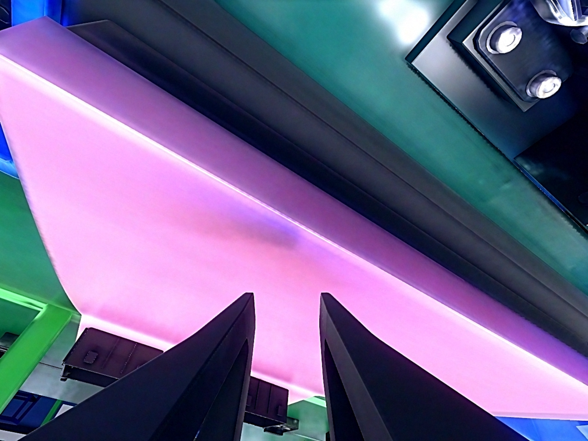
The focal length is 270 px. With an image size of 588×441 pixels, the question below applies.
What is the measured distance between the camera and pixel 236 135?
0.123 meters

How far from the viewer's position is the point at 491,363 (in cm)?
17.8

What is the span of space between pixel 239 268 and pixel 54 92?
9.8 centimetres

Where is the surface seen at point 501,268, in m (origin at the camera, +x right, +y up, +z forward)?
(0.158, -0.037, 0.205)

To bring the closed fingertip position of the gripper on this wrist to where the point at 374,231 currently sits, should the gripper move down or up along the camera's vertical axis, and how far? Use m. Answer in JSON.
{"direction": "up", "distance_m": 0.025}

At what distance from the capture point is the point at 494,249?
0.193 m

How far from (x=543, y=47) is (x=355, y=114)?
0.328ft

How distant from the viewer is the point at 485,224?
223 mm

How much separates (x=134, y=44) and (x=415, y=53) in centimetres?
15.3

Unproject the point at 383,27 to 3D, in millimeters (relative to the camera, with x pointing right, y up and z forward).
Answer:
(54, 118, 164)

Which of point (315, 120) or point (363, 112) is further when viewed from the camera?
point (363, 112)

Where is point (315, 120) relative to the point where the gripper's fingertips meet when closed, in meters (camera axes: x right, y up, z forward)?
(0.014, 0.083, 0.050)

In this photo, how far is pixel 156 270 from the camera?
16.4 cm

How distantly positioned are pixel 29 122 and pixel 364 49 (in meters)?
0.175

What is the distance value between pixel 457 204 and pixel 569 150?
68mm

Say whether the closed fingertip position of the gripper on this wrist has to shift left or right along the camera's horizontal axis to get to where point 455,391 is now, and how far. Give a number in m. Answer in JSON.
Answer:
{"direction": "right", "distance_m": 0.025}

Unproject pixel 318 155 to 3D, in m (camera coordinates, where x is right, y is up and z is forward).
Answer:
(0.014, 0.038, 0.156)

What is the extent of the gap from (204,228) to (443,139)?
0.189 m

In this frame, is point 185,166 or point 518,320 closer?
point 185,166

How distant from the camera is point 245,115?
0.140 m

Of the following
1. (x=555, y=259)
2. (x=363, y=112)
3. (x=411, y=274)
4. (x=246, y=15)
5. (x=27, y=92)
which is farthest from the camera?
(x=555, y=259)

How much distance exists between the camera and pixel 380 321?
159 mm

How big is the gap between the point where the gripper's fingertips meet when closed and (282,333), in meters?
0.135

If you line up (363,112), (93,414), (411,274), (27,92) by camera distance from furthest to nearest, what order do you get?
(363,112), (411,274), (27,92), (93,414)

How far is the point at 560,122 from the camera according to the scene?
175mm

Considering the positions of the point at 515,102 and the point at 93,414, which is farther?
the point at 515,102

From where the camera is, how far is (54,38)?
8.6 cm
